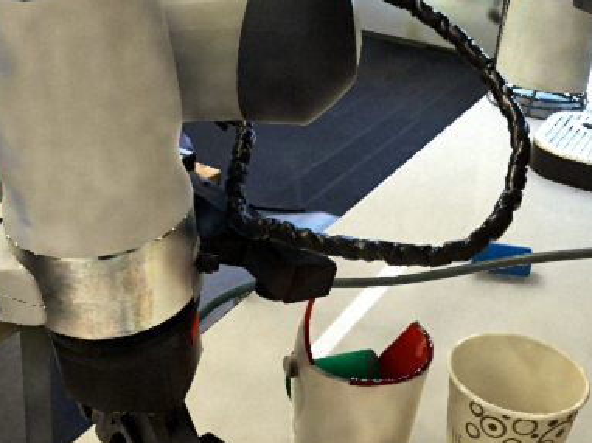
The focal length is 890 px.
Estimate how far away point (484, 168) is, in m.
1.170
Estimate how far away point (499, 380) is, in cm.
59.5
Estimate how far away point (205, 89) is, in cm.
43.8
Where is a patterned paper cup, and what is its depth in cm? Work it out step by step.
Position in the image: (499, 401)
Edge pixels: (445, 437), (565, 440)
Apparent span = sqrt((565 - 445)^2 + (440 - 437)^2) = 120 px
Real span: about 7.3 cm
Distance = focal length * real span / apparent span = 890 * 7.3 / 120 = 54.1 cm
